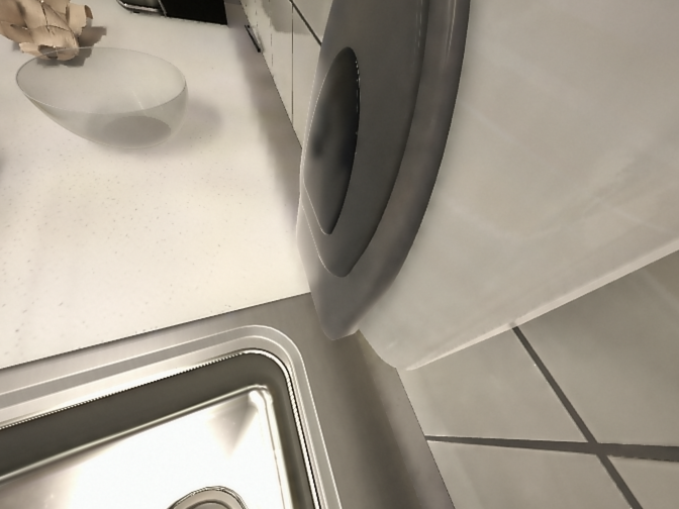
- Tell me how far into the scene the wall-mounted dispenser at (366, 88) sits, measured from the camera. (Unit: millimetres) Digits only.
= 58
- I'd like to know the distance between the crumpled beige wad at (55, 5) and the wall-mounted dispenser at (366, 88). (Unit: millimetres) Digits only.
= 956
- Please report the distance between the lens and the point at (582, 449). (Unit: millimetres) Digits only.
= 124
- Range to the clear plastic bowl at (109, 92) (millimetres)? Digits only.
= 491
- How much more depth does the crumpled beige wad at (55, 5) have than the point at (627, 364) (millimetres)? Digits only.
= 506
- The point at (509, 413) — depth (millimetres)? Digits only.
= 163
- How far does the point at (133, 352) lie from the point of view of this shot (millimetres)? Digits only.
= 289
